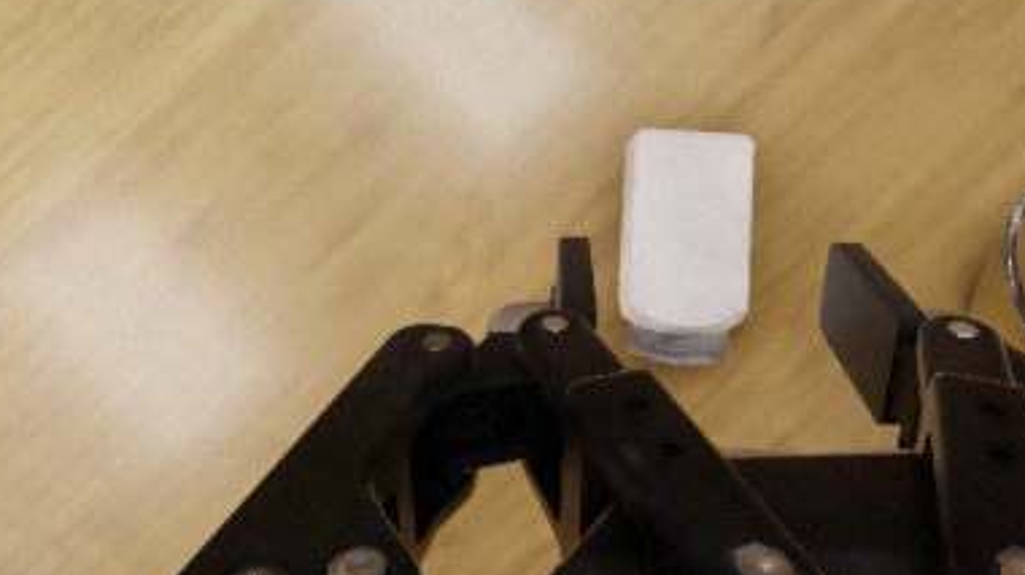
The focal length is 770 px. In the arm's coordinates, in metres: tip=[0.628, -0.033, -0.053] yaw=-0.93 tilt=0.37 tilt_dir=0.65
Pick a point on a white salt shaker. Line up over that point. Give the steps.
White salt shaker: pixel (705, 282)
Going straight down, the gripper lands at: (673, 258)
Offset right in the image ≈ 0.010 m
Offset up in the image ≈ -0.007 m
Image right, in the arm's axes = (cos(yaw), sin(yaw)) = (cos(-0.93), sin(-0.93)) = (0.598, -0.802)
Image up, in the arm's axes = (-sin(yaw), cos(yaw)) = (0.802, 0.598)
Move = offset right × image right + offset up × image up = 0.010 × (0.598, -0.802) + (-0.007) × (0.802, 0.598) = (0.000, -0.012) m
Target = tip + move = (0.628, -0.033) + (0.000, -0.012) = (0.628, -0.045) m
Distance to move = √(0.000² + (-0.012)²) = 0.012 m
Lined up already (within 0.02 m)? 0.012 < 0.02, so yes
